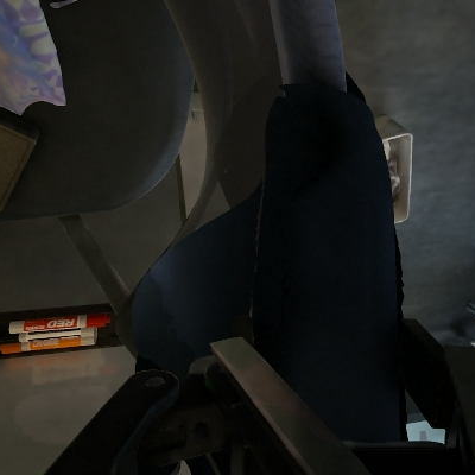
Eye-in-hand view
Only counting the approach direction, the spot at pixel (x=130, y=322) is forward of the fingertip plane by 12.7 in.
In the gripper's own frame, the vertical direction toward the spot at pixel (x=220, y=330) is down.
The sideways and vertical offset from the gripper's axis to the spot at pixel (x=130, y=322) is 6.5 in to the left and 5.0 in down.
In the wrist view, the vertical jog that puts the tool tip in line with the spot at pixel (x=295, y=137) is 3.0 in up.
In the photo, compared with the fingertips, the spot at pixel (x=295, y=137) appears higher.
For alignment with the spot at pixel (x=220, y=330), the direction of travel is left.
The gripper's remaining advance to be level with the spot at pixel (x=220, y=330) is 2.6 in.
